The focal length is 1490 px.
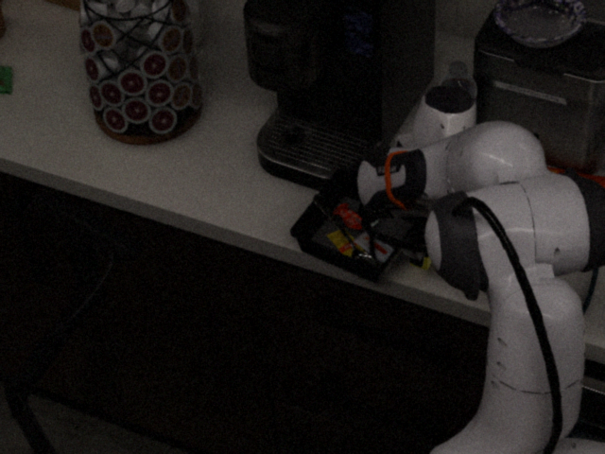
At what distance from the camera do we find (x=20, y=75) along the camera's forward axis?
2759mm

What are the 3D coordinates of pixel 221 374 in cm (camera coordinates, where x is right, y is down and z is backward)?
(-15.3, 27.9, -282.5)

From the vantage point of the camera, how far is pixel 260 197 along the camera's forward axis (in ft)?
8.270

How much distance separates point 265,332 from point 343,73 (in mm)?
497

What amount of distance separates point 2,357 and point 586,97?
4.670 feet

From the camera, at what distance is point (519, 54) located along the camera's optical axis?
2.409m

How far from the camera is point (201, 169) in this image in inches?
101.23

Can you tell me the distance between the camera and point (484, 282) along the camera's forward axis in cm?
163.6

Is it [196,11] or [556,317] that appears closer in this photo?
[556,317]

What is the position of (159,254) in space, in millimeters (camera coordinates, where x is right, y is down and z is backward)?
(-253, 49, -2634)

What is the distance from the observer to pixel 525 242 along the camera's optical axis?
5.335 ft

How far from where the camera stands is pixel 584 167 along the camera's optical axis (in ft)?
8.226

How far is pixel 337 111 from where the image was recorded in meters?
2.547

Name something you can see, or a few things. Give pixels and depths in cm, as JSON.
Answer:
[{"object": "coffee pod carousel", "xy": [128, 105], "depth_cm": 255.2}, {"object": "black tray", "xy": [315, 230], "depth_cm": 245.5}]

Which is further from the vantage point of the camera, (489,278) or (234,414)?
(234,414)

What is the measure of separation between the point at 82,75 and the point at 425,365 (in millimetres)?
835

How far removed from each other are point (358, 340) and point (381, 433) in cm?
25.8

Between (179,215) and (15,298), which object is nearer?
(179,215)
